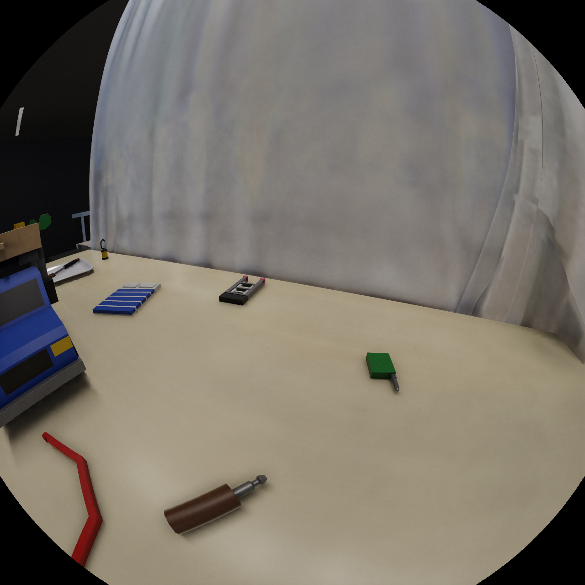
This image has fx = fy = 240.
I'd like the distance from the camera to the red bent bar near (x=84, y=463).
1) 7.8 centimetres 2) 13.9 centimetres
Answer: 1
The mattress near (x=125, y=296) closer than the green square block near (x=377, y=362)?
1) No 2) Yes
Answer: 1
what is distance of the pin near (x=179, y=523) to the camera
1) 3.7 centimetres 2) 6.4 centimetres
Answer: 2
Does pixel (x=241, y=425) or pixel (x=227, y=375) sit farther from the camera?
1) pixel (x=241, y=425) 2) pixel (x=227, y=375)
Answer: 2
